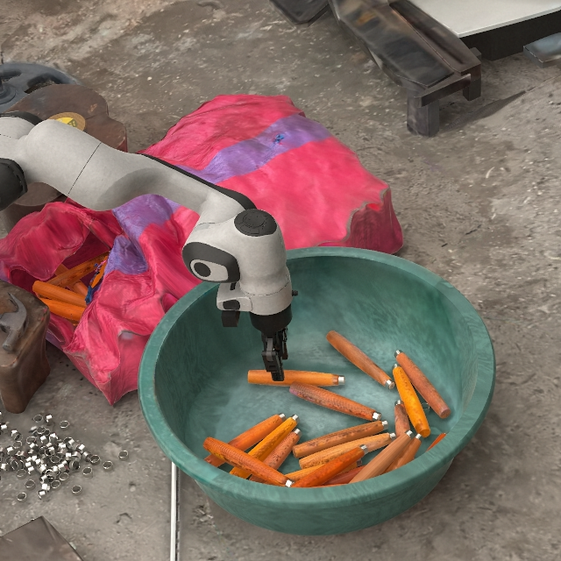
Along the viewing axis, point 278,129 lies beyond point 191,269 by 1.4 ft.
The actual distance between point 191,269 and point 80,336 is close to 1.0 ft.
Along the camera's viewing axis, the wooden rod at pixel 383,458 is 8.6 ft out.
